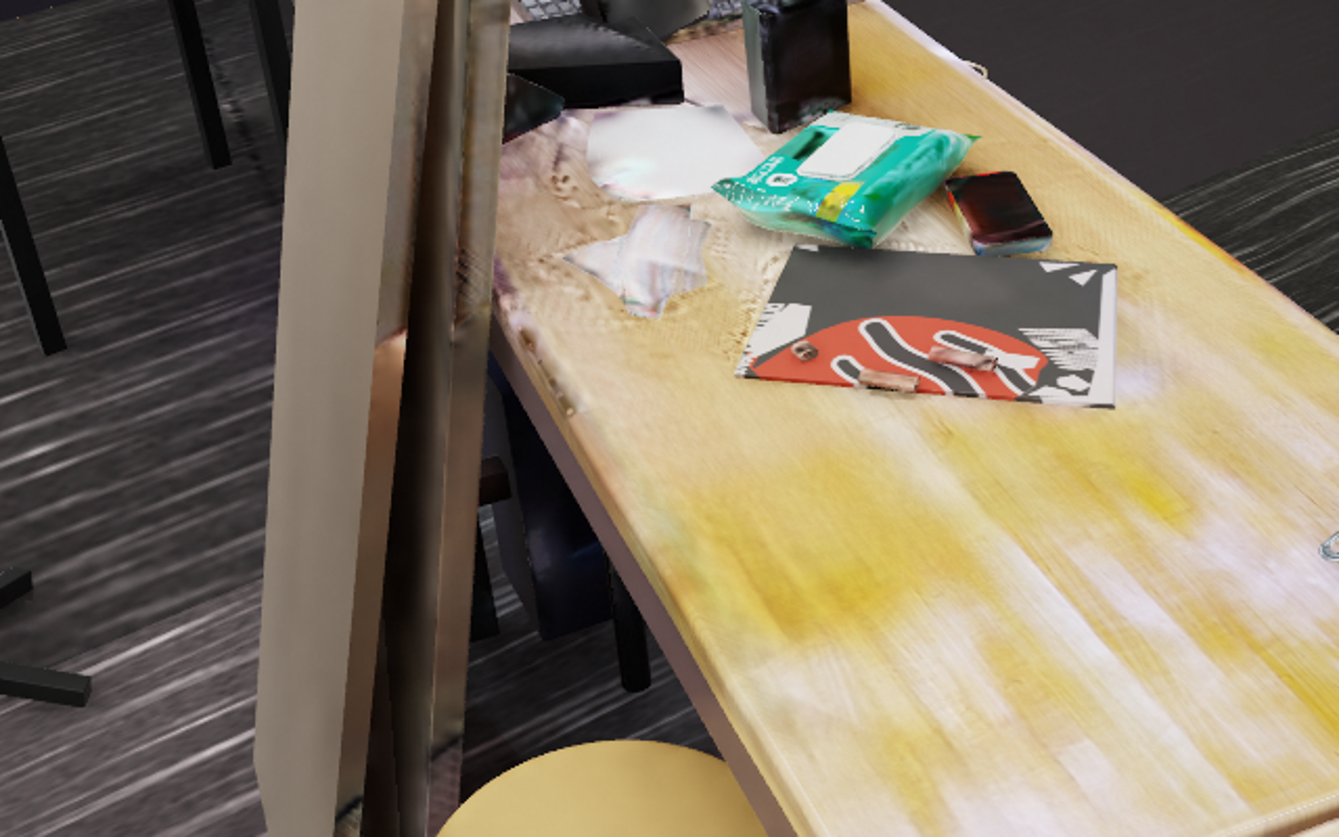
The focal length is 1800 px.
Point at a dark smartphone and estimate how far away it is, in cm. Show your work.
Position in the image: (999, 233)
Edges: (956, 219), (1037, 208)
Span in pixels = √((1037 − 956)² + (219 − 208)²) = 82 px
Actual span ≈ 7.5 cm
Distance from the camera = focal length × actual span ÷ span in pixels = 1800 × 7.5 ÷ 82 = 164.6 cm
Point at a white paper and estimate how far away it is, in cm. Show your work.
Position in the image: (649, 168)
Edges: (586, 158), (757, 148)
Span in pixels = √((757 − 586)² + (158 − 148)²) = 171 px
Actual span ≈ 17.5 cm
Distance from the camera = focal length × actual span ÷ span in pixels = 1800 × 17.5 ÷ 171 = 184.2 cm
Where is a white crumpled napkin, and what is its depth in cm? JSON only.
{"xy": [676, 241], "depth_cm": 167.8}
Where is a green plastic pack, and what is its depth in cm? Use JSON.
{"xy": [875, 176], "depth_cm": 163.7}
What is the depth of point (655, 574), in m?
1.303
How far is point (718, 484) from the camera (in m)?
1.364
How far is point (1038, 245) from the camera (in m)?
1.605
